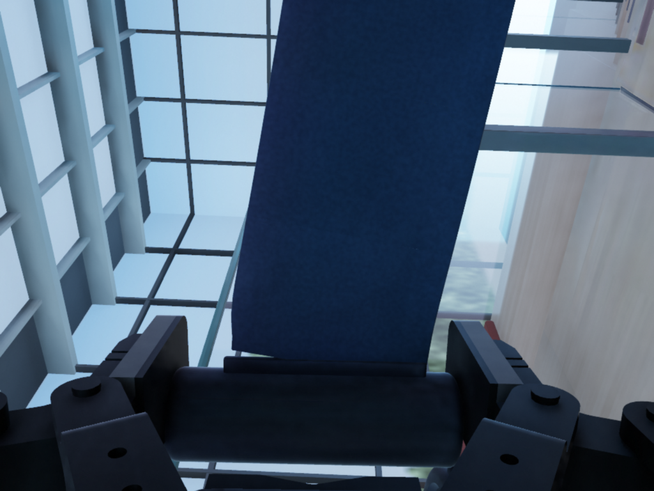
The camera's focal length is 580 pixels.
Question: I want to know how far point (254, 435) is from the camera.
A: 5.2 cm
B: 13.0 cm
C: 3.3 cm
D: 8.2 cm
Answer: B

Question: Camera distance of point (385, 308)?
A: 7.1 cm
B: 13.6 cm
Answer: B

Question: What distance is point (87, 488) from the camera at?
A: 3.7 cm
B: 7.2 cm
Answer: B

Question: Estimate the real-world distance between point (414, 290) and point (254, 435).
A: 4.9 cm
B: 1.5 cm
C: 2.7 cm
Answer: A

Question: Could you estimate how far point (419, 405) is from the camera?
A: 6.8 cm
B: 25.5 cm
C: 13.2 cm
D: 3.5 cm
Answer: C

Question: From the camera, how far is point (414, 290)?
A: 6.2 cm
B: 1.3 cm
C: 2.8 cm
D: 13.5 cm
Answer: D

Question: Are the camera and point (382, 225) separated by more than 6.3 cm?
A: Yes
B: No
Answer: A

